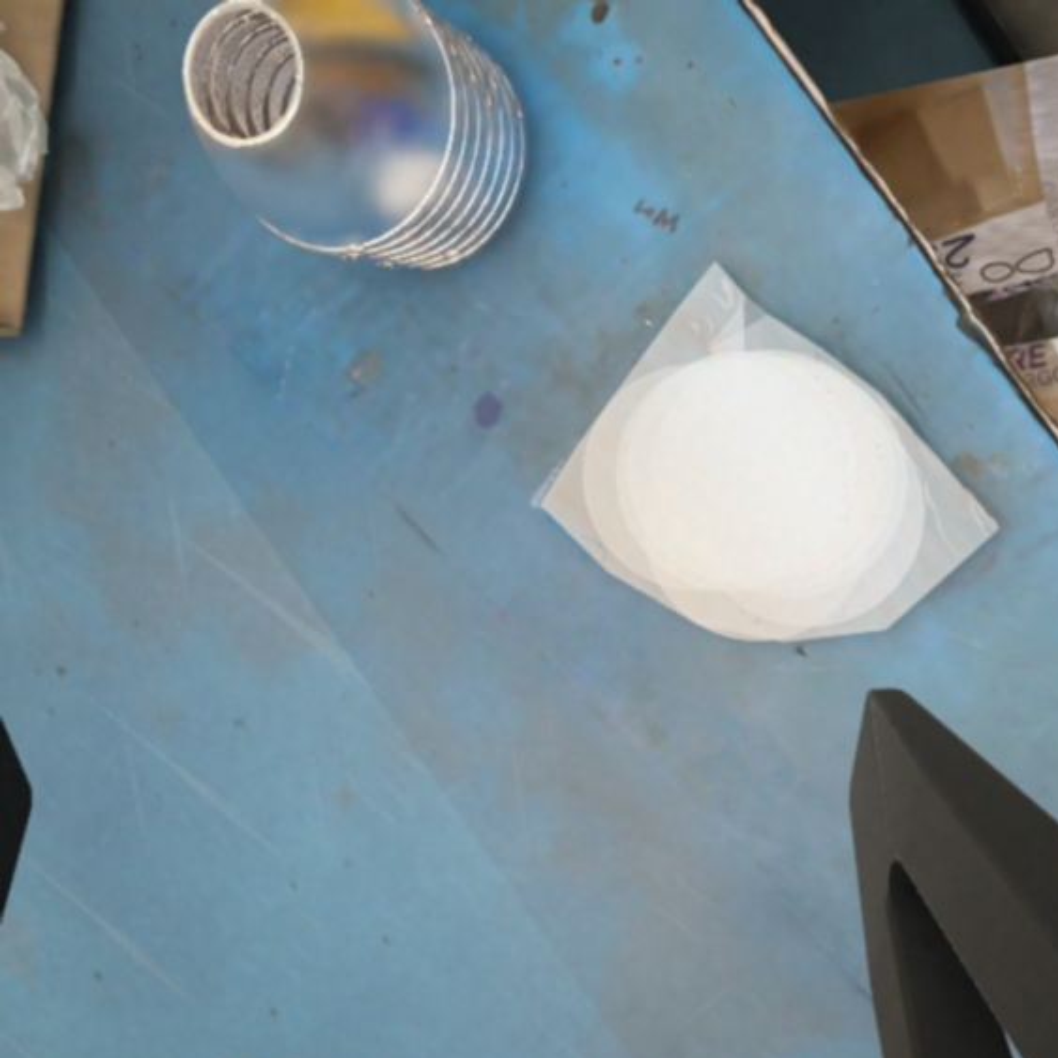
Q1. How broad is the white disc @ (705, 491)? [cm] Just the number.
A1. 6.7

